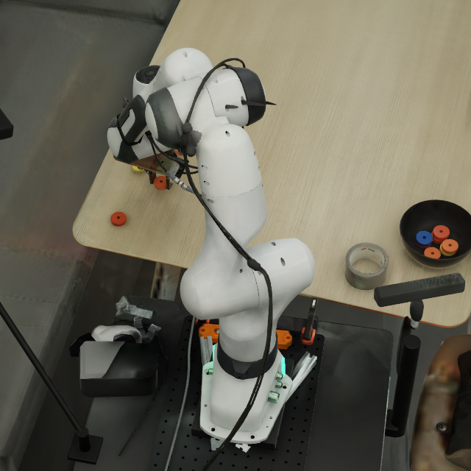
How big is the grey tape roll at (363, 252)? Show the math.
Real span ≈ 10.4 cm
Opposite edges: (366, 242), (366, 289)
Span in the image = 289 − 242 = 47 px
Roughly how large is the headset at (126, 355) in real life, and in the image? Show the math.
Real span ≈ 16.0 cm
Opposite edges: (79, 357), (157, 355)
Span in the image = √((157 − 79)² + (357 − 355)²) = 78 px
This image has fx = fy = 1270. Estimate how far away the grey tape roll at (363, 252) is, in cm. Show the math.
Depth = focal length × real span / span in the image = 1270 × 10.4 / 47 = 281.0 cm
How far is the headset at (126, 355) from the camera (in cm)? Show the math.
Depth = focal length × real span / span in the image = 1270 × 16.0 / 78 = 260.5 cm
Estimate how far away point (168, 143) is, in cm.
223.6
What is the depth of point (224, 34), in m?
3.279
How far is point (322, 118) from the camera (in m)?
3.086
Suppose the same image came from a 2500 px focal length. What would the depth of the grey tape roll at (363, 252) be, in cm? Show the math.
Depth = focal length × real span / span in the image = 2500 × 10.4 / 47 = 553.2 cm
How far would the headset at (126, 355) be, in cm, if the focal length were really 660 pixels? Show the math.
Depth = focal length × real span / span in the image = 660 × 16.0 / 78 = 135.4 cm
